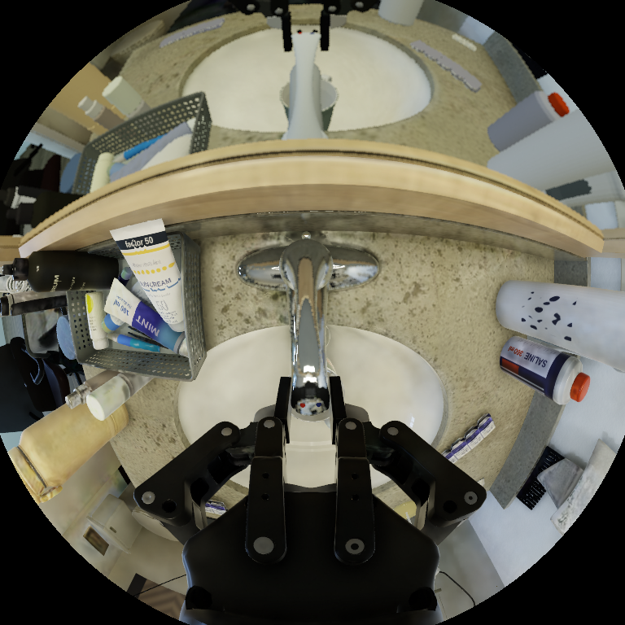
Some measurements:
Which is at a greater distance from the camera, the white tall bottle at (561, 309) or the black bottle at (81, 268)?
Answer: The black bottle.
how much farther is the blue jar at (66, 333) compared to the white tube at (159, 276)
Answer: 3.3 centimetres.
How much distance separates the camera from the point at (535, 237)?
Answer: 15.3 centimetres.
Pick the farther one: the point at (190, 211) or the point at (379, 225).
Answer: The point at (379, 225).
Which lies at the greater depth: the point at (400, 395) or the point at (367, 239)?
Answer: The point at (400, 395).
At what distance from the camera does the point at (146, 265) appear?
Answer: 16.5 centimetres.
